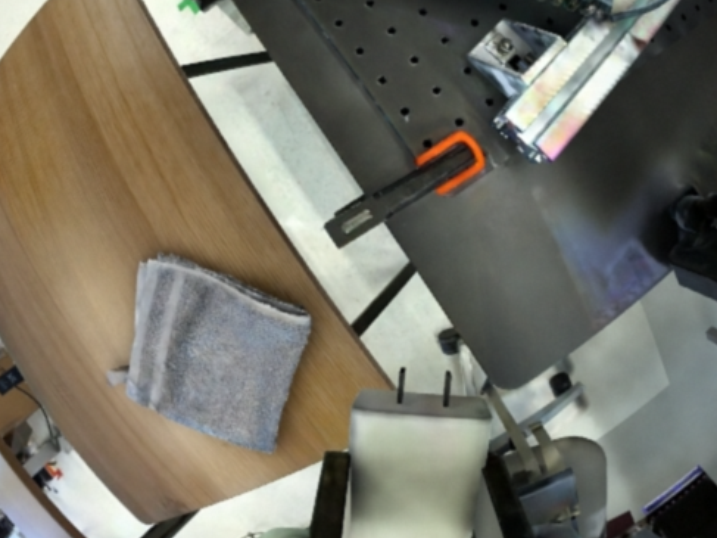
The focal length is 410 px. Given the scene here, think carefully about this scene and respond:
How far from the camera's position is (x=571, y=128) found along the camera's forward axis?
0.200 m

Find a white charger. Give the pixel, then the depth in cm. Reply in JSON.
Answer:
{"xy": [417, 447], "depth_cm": 9.8}

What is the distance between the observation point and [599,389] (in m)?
1.124

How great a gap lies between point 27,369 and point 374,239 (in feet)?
2.770

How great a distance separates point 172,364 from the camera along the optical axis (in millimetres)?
369

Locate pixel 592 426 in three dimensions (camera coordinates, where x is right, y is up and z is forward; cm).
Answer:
(78.6, -55.6, 115.6)

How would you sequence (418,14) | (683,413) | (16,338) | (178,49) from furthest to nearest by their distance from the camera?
(683,413) → (178,49) → (16,338) → (418,14)

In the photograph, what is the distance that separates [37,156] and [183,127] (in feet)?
0.686

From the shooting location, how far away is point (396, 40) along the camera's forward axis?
232 mm

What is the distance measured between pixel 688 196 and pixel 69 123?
0.588 metres

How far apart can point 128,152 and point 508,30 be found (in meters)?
0.352

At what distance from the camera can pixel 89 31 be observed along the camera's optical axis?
318 millimetres

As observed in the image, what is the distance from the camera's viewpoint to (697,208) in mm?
223

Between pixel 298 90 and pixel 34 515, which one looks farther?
pixel 34 515

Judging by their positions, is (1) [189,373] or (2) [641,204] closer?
(2) [641,204]

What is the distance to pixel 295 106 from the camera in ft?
3.275

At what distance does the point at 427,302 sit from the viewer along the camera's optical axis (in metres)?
1.091

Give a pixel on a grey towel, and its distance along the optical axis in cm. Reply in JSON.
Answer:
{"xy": [223, 385], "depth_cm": 37.2}

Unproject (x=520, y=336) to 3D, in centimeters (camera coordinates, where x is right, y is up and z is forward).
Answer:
(12.0, -5.2, 28.3)
